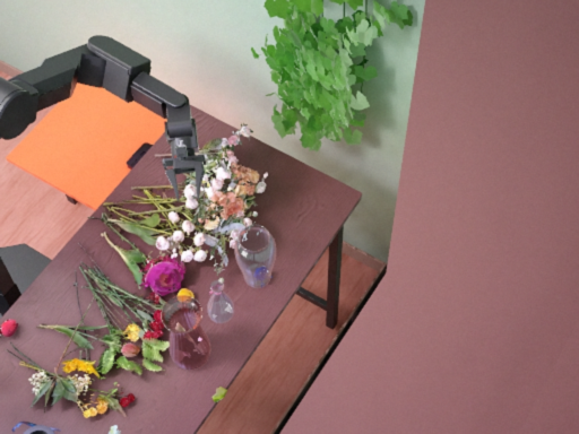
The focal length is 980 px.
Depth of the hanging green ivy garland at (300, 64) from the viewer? 2.52 metres
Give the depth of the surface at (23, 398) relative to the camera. 2.41 metres
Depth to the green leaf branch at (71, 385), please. 2.37 metres
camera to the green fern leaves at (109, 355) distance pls 2.45 metres
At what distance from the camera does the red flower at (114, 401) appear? 2.39 metres
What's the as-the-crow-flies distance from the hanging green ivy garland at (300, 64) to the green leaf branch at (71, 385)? 0.99 metres
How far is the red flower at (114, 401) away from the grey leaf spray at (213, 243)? 0.47 metres
